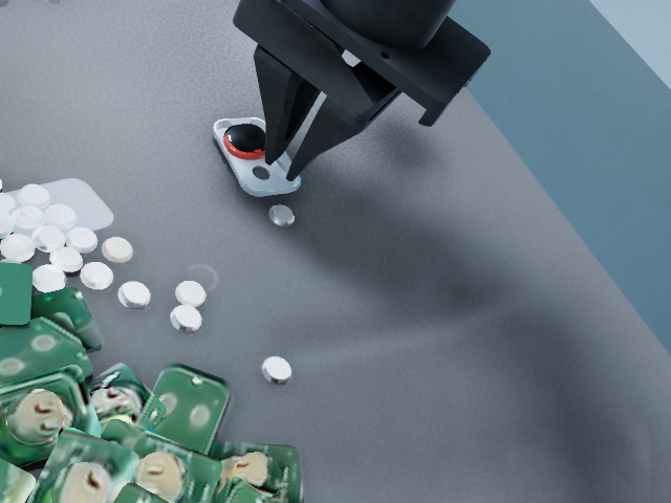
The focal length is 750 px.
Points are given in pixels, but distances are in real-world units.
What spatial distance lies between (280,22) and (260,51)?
1.6 centimetres

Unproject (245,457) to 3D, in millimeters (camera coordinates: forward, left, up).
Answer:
(297, 35, -81)

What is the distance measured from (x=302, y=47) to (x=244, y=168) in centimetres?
11.0

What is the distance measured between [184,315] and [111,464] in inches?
3.04

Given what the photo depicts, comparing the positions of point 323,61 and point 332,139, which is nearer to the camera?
point 323,61

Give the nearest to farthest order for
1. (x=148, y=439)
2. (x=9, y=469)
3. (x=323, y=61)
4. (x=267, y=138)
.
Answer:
(x=9, y=469), (x=148, y=439), (x=323, y=61), (x=267, y=138)

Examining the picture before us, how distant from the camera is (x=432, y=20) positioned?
29.5 centimetres

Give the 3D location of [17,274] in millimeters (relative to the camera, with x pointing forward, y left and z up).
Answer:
(303, 128, -9)

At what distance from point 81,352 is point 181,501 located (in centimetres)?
7.1

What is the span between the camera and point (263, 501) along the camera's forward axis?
0.29 meters

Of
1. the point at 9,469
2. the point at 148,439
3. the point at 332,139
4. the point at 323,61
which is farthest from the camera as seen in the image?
the point at 332,139

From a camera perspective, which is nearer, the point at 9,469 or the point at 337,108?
the point at 9,469

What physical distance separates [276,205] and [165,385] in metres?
0.12

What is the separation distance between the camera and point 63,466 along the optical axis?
26.3 centimetres

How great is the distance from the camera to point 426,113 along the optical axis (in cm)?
29.4

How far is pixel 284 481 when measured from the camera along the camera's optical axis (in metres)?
0.30

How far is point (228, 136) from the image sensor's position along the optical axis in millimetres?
403

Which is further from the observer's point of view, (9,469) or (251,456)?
(251,456)

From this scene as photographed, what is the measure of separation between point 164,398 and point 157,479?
0.04 meters

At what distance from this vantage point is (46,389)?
0.903ft

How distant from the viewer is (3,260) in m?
0.31

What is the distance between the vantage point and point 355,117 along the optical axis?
0.31 meters

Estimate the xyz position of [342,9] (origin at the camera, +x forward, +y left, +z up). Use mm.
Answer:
(291, -3, 93)
